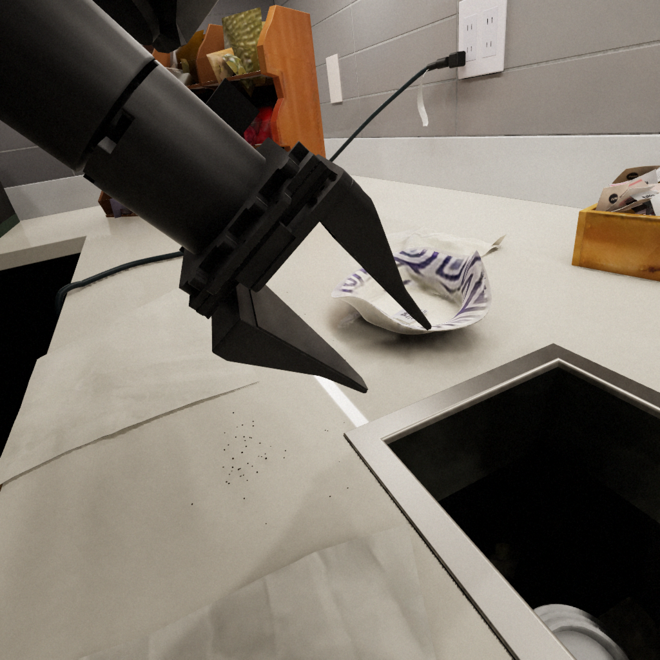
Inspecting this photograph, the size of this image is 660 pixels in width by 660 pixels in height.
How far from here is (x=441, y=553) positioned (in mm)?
188

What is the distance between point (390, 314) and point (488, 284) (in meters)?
0.10

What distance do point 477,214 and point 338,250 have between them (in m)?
0.25

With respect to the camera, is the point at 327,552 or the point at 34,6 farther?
the point at 327,552

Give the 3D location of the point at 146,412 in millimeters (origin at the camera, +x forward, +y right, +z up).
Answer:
(315, -138, -62)

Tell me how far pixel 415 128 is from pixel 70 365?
87.4 centimetres

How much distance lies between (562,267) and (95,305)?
571mm

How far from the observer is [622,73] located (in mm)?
549

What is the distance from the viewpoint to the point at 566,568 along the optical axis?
0.42 m

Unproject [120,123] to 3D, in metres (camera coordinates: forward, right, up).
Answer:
(0.159, -0.080, 0.079)

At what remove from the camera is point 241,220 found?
6.75 inches

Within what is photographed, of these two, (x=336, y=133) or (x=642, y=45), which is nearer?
(x=642, y=45)

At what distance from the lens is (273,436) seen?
0.28 meters

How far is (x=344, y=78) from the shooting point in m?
1.17

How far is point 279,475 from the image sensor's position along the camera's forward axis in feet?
0.81

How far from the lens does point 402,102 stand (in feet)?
3.20

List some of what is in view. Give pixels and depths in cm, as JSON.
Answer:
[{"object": "large white paper towel", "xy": [135, 381], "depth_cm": 35.7}, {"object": "black cord", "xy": [109, 272], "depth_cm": 65.2}]

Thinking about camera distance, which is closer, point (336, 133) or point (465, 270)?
point (465, 270)
